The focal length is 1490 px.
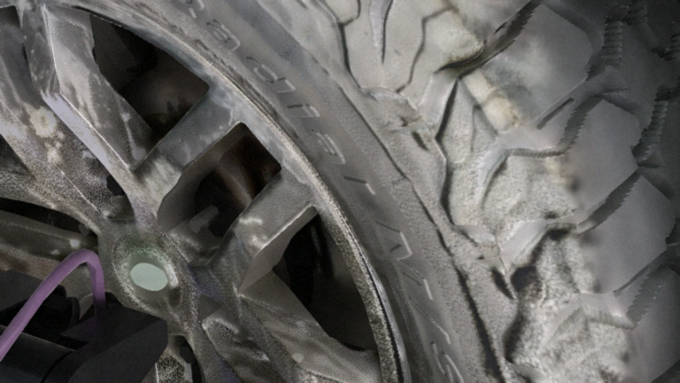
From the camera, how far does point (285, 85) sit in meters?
0.827

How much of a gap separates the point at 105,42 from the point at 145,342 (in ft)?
1.098

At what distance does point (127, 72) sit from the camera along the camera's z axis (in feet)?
3.406

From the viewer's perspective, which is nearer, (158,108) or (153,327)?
(153,327)

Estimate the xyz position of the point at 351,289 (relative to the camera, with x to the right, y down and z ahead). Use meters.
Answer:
(0.008, 0.069, 1.045)

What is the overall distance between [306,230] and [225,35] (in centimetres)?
23.6

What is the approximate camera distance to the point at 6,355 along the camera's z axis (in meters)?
0.694

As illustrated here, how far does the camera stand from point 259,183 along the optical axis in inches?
40.65

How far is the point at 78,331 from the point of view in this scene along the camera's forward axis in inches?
28.77

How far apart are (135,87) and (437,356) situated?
0.341 m

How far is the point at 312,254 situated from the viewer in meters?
1.052

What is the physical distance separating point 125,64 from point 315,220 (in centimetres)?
17.1

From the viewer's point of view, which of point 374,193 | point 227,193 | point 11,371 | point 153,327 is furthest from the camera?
point 227,193

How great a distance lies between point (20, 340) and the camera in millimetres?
705

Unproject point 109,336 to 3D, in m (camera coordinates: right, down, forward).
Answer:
(-0.114, 0.071, 0.732)

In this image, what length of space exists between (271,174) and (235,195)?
1.30 inches

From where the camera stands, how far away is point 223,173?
1025mm

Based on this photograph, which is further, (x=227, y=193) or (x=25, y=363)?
(x=227, y=193)

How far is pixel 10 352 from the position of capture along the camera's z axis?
69.6 cm

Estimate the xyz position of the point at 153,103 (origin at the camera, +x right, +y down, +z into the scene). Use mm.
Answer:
(-135, -64, 1076)

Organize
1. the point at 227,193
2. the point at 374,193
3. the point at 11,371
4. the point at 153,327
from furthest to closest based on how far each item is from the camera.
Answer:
the point at 227,193, the point at 374,193, the point at 153,327, the point at 11,371

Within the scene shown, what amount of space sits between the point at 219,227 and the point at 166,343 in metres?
0.260

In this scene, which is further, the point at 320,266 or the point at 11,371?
the point at 320,266
